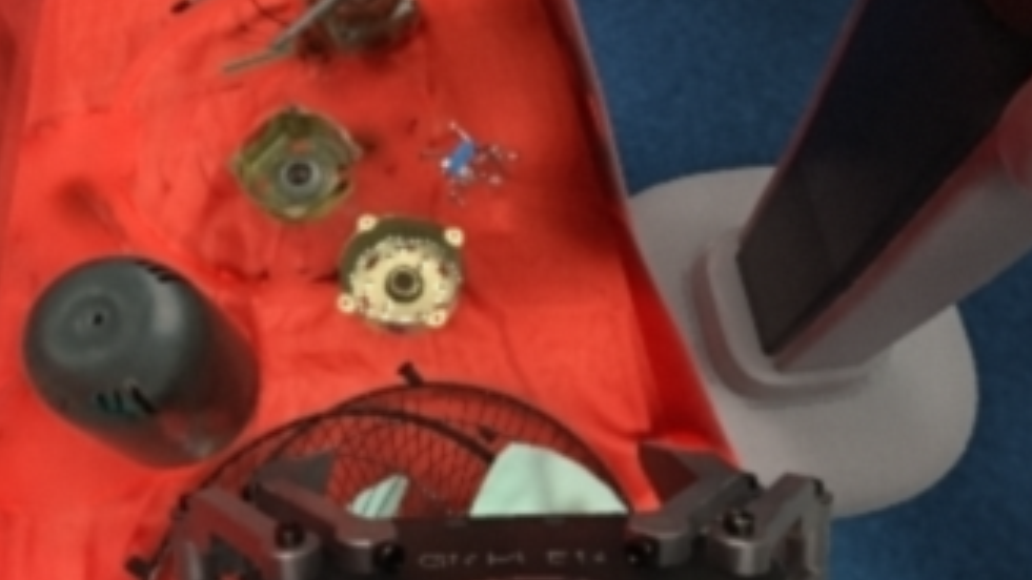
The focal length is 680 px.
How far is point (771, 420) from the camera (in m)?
0.946
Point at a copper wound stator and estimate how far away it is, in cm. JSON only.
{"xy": [380, 14], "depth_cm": 50.6}
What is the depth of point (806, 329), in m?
0.785
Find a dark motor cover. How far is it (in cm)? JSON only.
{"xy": [146, 386], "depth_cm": 34.7}
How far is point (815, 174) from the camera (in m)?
0.670
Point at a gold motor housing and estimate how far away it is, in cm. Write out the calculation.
Location: (263, 159)
Endpoints: (256, 207), (340, 123)
Apparent size = √((340 − 256)² + (207 − 123)²) = 119 px
Physical size ≈ 8.8 cm
Distance from the camera = focal length × physical size / apparent size = 680 × 8.8 / 119 = 50.3 cm
